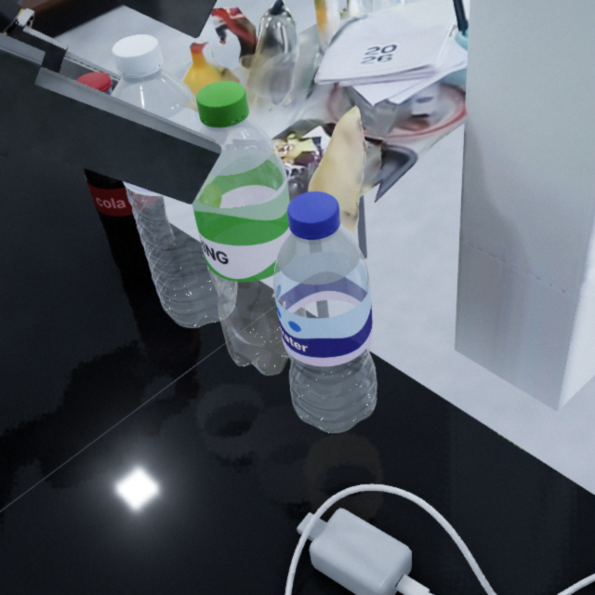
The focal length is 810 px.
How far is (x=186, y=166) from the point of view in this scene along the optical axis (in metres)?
0.216

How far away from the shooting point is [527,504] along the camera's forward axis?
524 mm

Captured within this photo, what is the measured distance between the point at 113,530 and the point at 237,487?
0.284 feet

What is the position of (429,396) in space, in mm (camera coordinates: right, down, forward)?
(96, 73, 595)

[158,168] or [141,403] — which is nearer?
[158,168]

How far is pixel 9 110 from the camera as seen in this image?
0.198 meters

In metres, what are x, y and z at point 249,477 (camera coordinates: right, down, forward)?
(-0.033, 0.124, 0.561)

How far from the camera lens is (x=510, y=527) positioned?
20.23 inches

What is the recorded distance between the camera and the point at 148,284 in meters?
0.716

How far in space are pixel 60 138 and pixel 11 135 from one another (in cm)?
1.2

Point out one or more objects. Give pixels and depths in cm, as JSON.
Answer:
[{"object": "white charger plug", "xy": [372, 564], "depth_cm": 47.6}, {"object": "white charging lead plug", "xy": [409, 587], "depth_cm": 47.5}, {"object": "white charging cable", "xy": [290, 581], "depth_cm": 48.8}, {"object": "small water bottle", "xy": [323, 270], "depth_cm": 47.7}]

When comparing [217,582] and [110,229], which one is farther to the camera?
[110,229]

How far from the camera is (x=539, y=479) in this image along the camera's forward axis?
1.760 ft

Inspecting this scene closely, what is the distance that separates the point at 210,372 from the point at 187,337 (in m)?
0.045

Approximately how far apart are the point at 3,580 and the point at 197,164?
0.412 meters

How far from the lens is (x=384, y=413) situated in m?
0.588

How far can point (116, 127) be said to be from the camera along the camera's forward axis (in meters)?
0.205

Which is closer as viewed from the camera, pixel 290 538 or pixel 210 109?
pixel 210 109
